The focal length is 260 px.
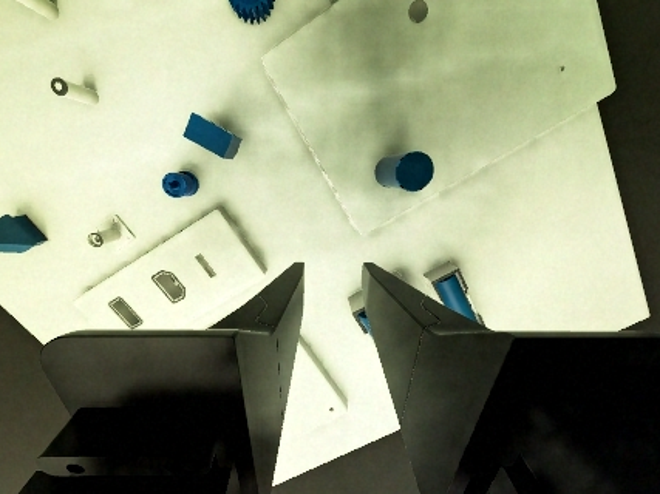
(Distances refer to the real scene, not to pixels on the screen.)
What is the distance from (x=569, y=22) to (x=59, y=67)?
258mm

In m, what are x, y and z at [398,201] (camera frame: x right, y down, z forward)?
(0.038, -0.026, 0.151)

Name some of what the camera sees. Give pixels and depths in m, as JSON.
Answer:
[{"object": "blue short cylinder", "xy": [396, 172], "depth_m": 0.110}, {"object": "small blue block", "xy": [8, 229], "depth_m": 0.137}, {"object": "blue stepped cylinder", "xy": [178, 189], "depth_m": 0.139}]

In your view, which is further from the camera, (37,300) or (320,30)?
(37,300)

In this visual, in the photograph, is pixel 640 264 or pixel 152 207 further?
pixel 640 264

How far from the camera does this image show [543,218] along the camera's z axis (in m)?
0.175

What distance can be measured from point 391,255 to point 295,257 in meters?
0.063

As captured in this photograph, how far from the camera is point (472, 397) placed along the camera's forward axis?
0.047 m

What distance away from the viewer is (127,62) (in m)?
0.132

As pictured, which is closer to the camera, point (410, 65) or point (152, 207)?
point (410, 65)

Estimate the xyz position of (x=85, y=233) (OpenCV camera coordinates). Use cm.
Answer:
(-15.4, -0.8, 15.6)

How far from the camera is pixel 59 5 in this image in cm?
12.3

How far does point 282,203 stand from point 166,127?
7.7cm

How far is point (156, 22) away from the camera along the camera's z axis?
5.07 inches

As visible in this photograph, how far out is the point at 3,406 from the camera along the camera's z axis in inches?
7.67

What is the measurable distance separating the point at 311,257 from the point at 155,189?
10.3 centimetres

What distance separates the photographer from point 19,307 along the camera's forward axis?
16.6cm

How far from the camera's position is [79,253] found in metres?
0.159
